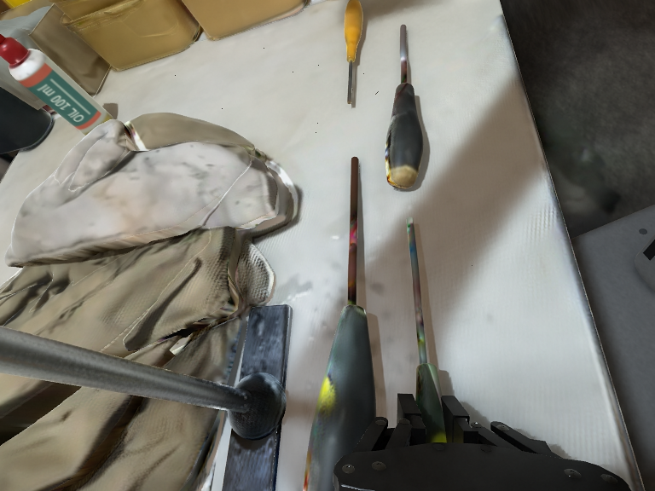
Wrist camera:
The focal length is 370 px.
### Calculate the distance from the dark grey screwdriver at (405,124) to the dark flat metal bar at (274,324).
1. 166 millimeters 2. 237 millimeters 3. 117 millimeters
1.

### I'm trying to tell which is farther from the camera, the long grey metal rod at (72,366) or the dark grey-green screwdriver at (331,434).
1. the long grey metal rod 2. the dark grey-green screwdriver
2.

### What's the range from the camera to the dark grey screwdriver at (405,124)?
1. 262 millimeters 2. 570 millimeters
1.

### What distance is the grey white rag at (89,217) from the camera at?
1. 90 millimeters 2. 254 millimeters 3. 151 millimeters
2.

